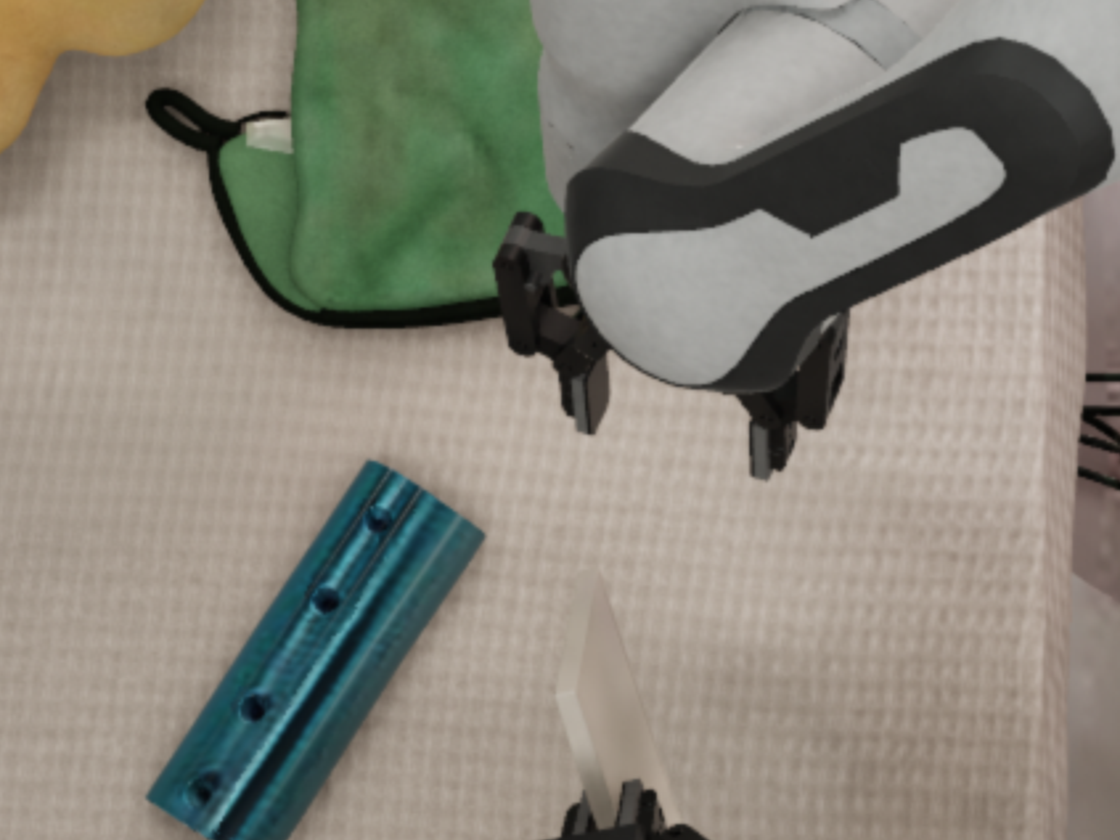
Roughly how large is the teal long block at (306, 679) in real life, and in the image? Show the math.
Actual size ≈ 17.0 cm
Opposite edges: (203, 837), (429, 493)
Apparent size = sqrt((429 - 203)^2 + (837 - 493)^2) = 412 px
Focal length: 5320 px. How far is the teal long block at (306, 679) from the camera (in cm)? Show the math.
Depth = focal length * actual size / apparent size = 5320 * 17.0 / 412 = 219.5 cm
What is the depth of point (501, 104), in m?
2.267
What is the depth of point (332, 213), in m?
2.259
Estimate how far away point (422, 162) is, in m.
2.263
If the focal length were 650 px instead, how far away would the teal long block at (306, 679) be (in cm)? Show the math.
Depth = focal length * actual size / apparent size = 650 * 17.0 / 412 = 26.8 cm
